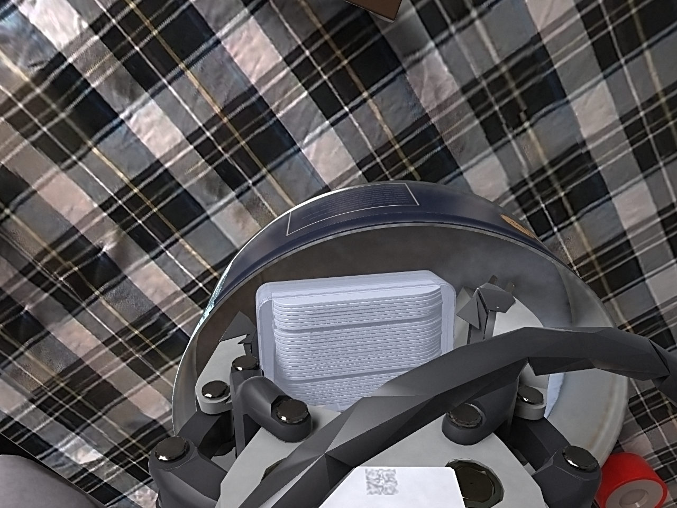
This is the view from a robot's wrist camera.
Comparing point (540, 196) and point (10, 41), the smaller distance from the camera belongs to point (10, 41).
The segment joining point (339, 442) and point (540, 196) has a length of 10.4 inches.
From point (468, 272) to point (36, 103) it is 10.4 inches.
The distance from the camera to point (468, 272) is 11.4 inches.
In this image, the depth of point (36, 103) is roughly 9.4 inches.
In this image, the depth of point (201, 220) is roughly 10.6 inches.
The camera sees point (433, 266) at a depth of 11.2 inches.
